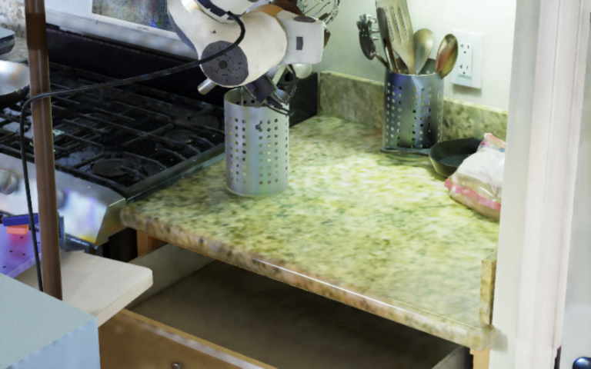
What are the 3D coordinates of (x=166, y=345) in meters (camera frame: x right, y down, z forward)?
(-0.210, 0.262, 2.188)

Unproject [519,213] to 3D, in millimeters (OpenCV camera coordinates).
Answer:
(332, 43, 2001)

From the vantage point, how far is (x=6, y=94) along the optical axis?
2841mm

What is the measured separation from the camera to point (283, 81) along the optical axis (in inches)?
112.81

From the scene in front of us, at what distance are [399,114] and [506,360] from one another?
718 millimetres

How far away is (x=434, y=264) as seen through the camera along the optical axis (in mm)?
2281

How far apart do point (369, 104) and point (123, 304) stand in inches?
38.30

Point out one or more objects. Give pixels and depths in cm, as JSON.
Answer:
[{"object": "stove grate", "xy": [129, 191], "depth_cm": 251.1}, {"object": "black kitchen utensil", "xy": [365, 39], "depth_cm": 267.0}, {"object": "steel utensil holder", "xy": [260, 175], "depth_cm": 263.0}]

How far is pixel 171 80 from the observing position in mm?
3020

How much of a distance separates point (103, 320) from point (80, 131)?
84.7 centimetres

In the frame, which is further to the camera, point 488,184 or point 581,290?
point 488,184

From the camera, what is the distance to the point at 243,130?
2.600 m

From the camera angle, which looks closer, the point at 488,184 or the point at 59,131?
the point at 488,184

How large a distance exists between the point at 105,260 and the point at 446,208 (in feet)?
2.217

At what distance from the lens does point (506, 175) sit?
6.538 ft

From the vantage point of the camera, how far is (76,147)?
2826 millimetres

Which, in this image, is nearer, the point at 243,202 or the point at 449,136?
the point at 243,202

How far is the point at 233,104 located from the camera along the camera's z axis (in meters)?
2.476
